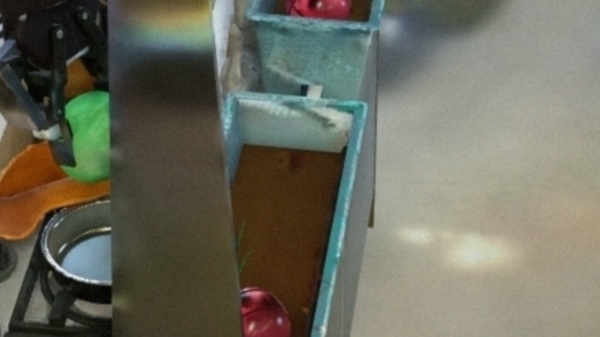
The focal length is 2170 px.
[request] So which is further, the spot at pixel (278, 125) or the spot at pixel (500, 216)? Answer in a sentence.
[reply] The spot at pixel (500, 216) is further.
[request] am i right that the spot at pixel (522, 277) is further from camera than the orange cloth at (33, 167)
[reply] Yes.
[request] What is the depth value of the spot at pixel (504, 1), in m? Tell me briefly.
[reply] Maybe 2.94m.
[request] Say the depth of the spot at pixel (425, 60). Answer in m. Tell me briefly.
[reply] Somewhere near 2.84m.
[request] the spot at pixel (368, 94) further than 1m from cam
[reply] Yes.
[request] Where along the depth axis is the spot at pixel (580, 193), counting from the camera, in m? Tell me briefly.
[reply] Close to 2.62m.
